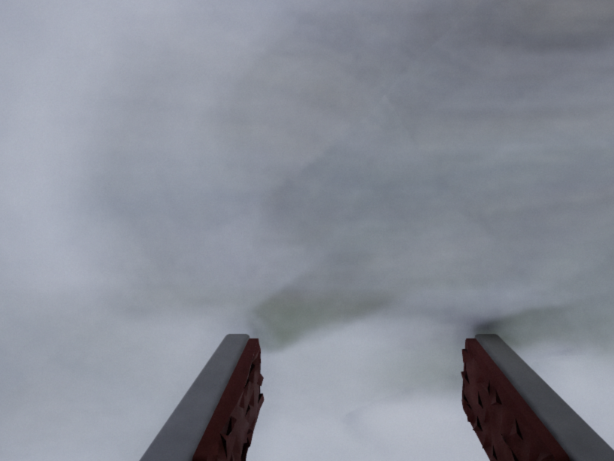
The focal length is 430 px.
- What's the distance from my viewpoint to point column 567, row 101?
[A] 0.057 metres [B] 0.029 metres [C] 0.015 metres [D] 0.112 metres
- A
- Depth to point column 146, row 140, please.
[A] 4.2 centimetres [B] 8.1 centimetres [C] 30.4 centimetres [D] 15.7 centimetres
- B
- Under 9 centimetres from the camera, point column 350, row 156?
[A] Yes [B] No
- A
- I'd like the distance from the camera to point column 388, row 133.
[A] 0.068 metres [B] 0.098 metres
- A
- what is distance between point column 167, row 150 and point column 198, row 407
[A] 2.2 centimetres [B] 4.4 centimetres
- B
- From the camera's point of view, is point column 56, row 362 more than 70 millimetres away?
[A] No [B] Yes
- B
